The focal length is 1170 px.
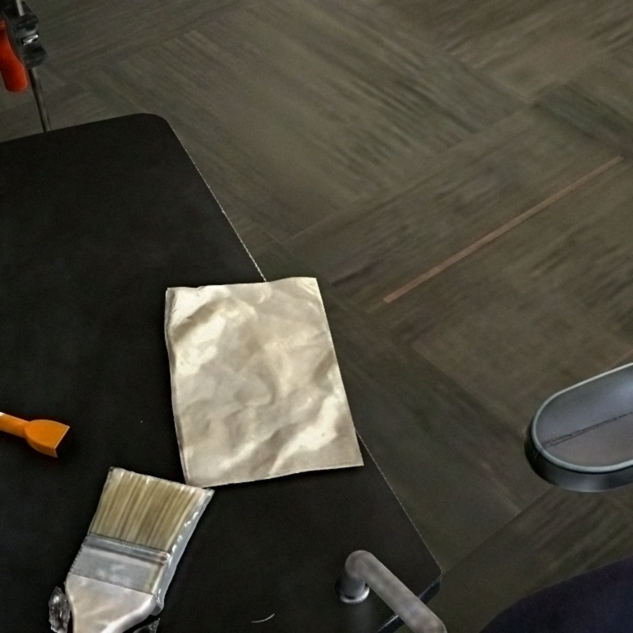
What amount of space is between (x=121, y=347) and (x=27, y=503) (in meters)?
0.130

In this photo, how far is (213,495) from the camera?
677mm

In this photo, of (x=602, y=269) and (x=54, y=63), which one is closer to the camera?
(x=602, y=269)

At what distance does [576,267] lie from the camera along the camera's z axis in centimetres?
184.8

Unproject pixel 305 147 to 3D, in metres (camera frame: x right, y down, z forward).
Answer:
(-0.020, -0.300, 2.068)

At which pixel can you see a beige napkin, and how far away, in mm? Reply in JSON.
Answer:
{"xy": [254, 335], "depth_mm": 761}

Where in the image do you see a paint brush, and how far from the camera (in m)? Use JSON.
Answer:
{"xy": [125, 543], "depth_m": 0.637}

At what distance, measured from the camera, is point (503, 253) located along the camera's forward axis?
6.138 feet

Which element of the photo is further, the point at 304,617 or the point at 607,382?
the point at 607,382

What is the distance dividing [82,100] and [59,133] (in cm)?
129.1

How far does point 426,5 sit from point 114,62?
0.654 metres

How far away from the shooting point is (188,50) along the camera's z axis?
90.05 inches

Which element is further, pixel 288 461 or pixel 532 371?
pixel 532 371

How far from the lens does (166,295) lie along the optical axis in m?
0.778

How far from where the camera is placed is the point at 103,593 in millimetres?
616

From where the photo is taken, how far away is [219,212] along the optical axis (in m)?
0.857

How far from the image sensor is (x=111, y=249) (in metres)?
0.828

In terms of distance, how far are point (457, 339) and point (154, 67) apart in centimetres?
89.3

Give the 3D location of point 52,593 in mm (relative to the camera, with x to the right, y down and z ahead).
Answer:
(-141, 148, 623)
